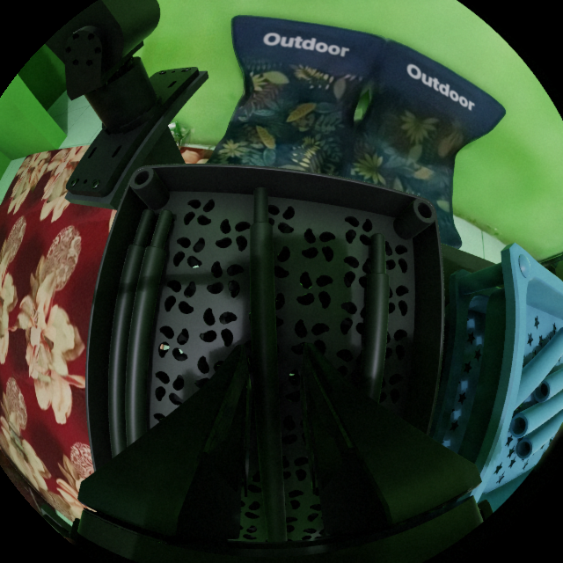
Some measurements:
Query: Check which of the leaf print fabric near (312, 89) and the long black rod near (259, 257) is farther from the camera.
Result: The leaf print fabric
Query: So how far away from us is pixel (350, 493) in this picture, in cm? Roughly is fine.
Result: 3 cm
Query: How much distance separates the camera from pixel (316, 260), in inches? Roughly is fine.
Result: 5 in
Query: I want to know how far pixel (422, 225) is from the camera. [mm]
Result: 105 mm
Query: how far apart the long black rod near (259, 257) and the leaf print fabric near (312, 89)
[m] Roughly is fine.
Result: 0.58 m
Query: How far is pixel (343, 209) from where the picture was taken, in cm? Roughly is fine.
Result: 13 cm
